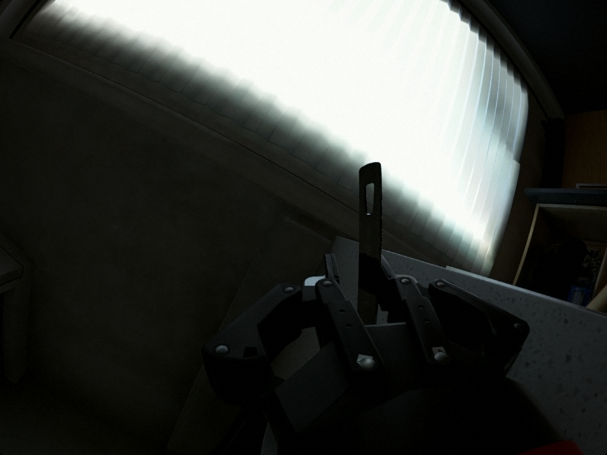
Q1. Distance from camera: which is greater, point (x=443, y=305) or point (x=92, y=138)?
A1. point (x=92, y=138)

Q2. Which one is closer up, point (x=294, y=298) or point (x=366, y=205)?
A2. point (x=294, y=298)

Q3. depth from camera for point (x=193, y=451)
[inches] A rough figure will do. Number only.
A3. 16

